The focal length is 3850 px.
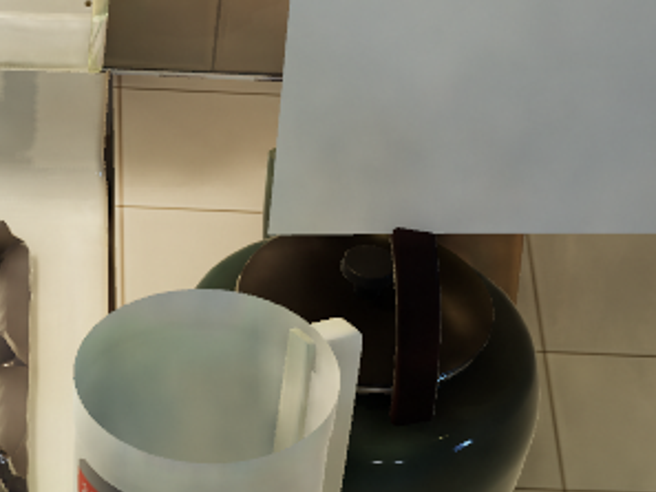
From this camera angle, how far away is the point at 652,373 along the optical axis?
2.152 metres

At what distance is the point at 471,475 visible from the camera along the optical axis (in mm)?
1981

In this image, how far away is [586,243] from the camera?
2237 mm

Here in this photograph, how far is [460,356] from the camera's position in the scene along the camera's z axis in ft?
6.503

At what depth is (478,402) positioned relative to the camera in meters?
1.984

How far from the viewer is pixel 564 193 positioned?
75.83 inches

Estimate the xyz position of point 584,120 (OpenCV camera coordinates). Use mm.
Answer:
(126, -62, 1905)

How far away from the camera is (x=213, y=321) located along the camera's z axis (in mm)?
1862

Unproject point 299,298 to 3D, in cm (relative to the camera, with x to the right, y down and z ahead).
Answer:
(-1.5, 2.8, 200.3)

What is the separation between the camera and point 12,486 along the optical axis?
79.86 inches

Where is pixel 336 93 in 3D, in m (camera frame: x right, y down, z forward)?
(0.004, -0.074, 1.875)

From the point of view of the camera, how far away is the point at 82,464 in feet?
5.911
